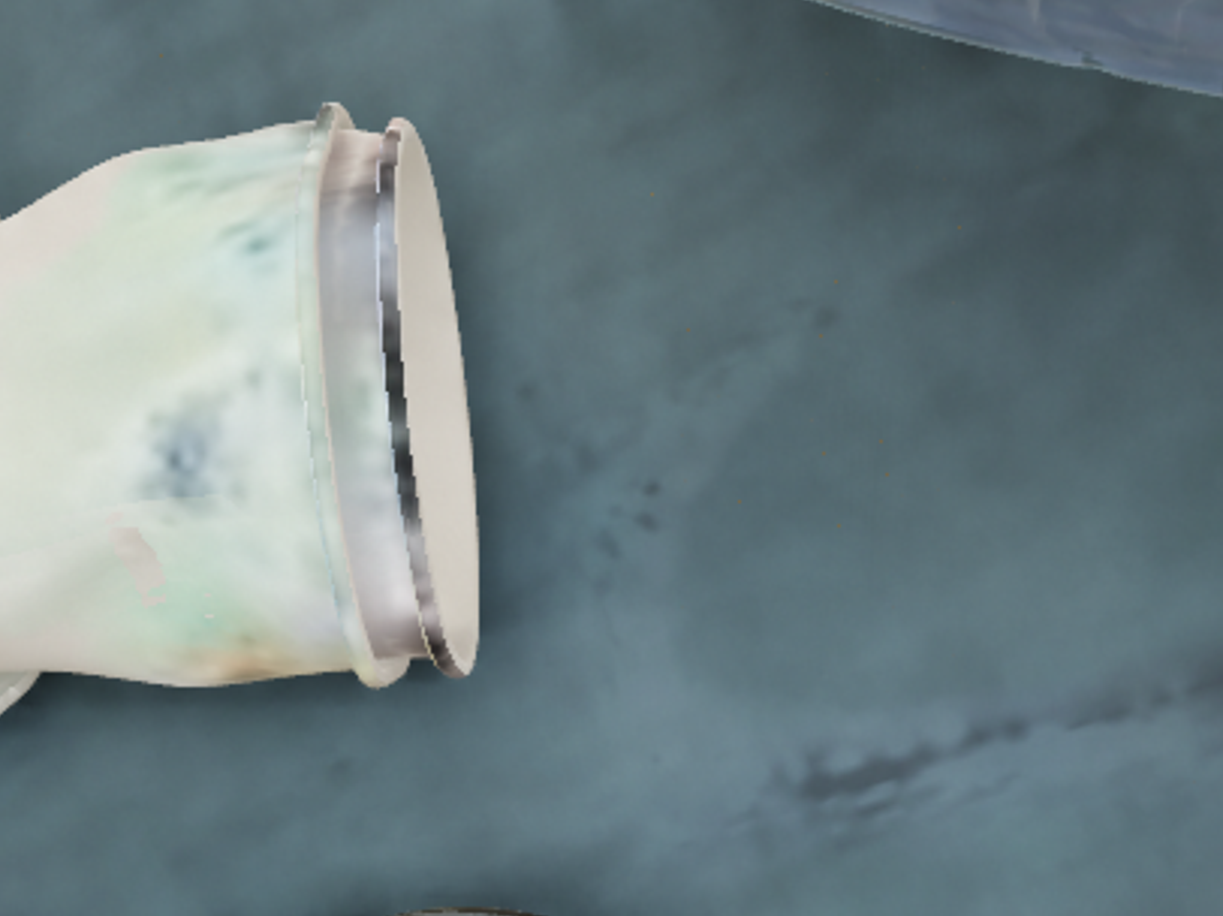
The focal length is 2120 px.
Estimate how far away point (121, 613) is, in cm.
26.9
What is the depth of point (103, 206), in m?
0.27
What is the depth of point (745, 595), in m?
0.31
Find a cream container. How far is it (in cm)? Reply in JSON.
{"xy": [405, 486], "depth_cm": 24.4}
